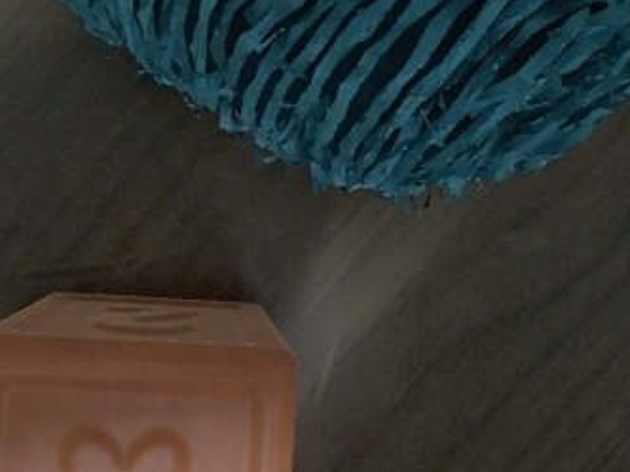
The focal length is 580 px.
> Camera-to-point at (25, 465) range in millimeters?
89
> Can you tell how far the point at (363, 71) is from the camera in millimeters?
77
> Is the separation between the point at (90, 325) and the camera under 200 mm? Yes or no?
Yes.
